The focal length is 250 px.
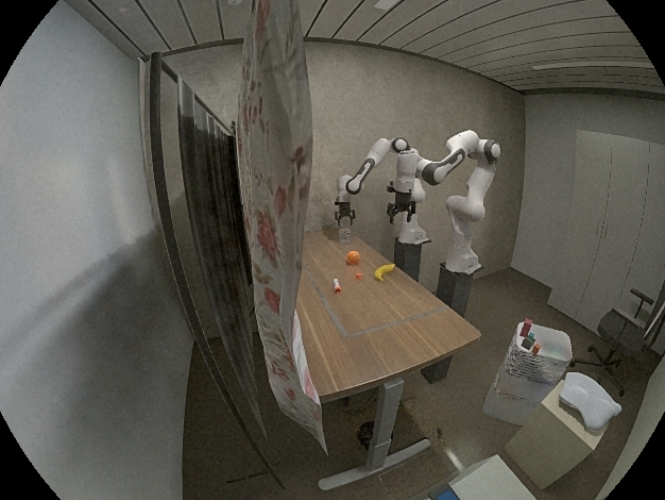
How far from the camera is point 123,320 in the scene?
966mm

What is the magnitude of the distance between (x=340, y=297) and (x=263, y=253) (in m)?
0.758

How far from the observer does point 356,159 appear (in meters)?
1.942

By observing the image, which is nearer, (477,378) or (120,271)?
(120,271)

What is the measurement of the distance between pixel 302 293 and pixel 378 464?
0.968 meters

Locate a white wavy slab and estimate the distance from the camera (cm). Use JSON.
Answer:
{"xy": [579, 388], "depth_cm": 65.3}

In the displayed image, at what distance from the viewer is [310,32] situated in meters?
1.337

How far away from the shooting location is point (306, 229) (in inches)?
79.47

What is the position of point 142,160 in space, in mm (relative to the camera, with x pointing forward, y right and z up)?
(1471, -1436, 678)

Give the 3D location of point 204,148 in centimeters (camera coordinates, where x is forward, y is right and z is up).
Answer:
(69.3, -40.5, 32.1)

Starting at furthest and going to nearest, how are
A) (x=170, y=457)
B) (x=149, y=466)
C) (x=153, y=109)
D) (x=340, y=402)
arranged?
(x=340, y=402)
(x=170, y=457)
(x=149, y=466)
(x=153, y=109)

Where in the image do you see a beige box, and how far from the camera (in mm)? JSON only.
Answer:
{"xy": [543, 434], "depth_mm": 692}

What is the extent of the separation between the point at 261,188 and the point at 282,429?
1.519 m

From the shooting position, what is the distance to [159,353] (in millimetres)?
1276

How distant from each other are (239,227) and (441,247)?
1971mm

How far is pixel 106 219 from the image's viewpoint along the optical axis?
0.953 metres

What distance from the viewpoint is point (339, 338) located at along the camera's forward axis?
0.849 m

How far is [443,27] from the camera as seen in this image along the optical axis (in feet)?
3.727

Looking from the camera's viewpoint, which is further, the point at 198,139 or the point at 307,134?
the point at 198,139
